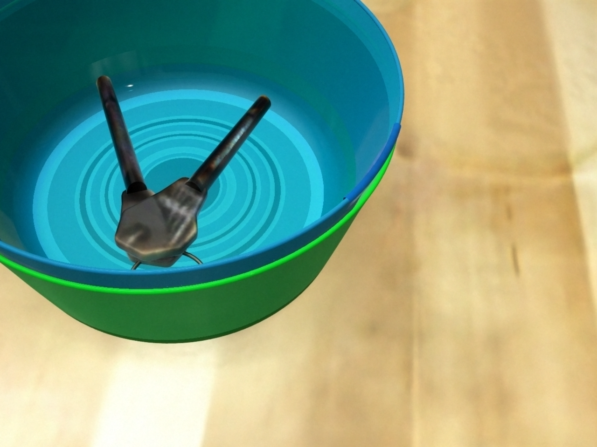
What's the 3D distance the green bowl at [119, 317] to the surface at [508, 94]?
about 165mm

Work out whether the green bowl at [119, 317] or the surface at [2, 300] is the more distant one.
the surface at [2, 300]

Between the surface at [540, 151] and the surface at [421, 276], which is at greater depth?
the surface at [540, 151]

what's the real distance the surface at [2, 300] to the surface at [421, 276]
about 119mm

